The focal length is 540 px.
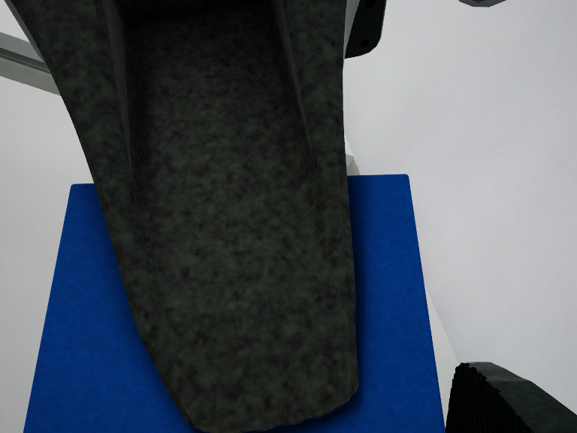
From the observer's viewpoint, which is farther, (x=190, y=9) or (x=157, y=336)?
(x=190, y=9)

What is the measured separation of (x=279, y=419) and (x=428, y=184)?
63.4cm

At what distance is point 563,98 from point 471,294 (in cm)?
20.7

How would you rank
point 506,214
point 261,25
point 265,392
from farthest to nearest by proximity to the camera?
point 506,214, point 261,25, point 265,392

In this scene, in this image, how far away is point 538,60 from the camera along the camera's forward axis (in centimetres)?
55.3

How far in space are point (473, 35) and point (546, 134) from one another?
208mm

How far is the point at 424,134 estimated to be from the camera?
0.70 meters

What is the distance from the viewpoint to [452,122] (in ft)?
2.15

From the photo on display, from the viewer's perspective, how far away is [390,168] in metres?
0.76

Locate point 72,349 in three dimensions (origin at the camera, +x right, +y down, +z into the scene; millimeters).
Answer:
(-27, 16, 67)

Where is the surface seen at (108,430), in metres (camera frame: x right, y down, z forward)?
(-0.021, 0.025, 0.062)

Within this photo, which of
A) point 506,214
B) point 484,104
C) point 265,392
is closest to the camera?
point 265,392

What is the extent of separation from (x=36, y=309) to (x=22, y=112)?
240 millimetres

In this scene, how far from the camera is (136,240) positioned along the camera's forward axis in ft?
0.22

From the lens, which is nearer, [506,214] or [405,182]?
[405,182]

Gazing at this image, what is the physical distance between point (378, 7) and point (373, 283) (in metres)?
0.08

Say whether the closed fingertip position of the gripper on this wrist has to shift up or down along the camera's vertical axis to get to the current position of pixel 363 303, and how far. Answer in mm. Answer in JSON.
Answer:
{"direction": "up", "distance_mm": 19}

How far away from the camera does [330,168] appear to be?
0.07m

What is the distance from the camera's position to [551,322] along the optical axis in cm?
45.4

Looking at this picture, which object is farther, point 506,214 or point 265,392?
point 506,214

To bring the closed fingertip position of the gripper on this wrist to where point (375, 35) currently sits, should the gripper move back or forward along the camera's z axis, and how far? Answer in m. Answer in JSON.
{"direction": "forward", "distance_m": 0.041}

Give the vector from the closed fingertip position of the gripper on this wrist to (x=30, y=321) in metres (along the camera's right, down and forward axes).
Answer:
(-0.160, 0.040, 0.274)

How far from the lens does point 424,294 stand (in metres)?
0.07

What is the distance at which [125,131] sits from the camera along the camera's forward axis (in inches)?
2.79

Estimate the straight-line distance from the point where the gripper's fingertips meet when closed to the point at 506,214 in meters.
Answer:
0.50

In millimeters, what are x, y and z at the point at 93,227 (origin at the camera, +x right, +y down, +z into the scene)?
(-27, 2, 75)

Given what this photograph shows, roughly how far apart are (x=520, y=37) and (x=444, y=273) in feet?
0.88
